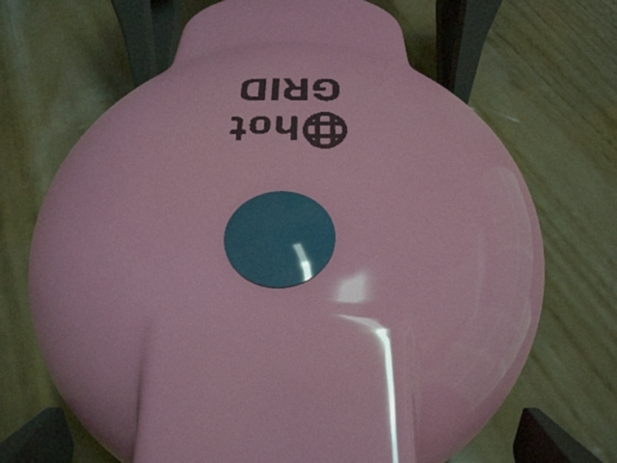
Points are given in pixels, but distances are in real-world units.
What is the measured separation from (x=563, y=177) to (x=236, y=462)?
16.9 centimetres

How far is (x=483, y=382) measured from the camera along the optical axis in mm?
104

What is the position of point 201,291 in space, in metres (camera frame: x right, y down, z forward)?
(-0.020, 0.011, 0.103)

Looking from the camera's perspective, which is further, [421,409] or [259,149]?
[259,149]

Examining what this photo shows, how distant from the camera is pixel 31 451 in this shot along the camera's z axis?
0.106 metres

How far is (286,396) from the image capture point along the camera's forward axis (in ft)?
0.311

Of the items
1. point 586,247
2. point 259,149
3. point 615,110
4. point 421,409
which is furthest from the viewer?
point 615,110

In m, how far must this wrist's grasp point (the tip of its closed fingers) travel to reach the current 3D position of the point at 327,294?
0.038

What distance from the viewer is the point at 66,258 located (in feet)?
0.367

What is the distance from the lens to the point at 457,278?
10.6cm

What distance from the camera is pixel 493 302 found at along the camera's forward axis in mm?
107

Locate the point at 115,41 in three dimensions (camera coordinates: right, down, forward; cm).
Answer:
(-8.8, -8.6, 25.4)

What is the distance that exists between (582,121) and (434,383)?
0.551 feet

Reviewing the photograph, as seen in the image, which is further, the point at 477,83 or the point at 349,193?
the point at 477,83

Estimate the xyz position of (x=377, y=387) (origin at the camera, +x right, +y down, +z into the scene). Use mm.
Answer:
(12, 27, 95)

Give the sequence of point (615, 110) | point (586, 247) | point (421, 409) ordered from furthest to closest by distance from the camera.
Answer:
1. point (615, 110)
2. point (586, 247)
3. point (421, 409)

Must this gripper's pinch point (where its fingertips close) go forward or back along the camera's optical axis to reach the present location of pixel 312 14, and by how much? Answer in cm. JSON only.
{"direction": "forward", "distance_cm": 3.5}

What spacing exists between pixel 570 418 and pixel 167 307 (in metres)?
0.124

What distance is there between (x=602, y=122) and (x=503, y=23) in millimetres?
68

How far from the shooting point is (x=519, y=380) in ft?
0.548

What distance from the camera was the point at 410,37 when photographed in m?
0.253

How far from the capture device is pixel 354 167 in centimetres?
11.7

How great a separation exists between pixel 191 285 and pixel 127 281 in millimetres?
13

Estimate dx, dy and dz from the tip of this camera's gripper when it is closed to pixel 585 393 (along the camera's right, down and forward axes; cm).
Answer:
(8.5, 0.5, 4.2)

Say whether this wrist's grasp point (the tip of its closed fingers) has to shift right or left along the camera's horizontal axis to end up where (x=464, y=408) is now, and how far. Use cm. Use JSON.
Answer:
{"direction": "right", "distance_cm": 3.2}

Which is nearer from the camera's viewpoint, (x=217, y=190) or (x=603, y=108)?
(x=217, y=190)
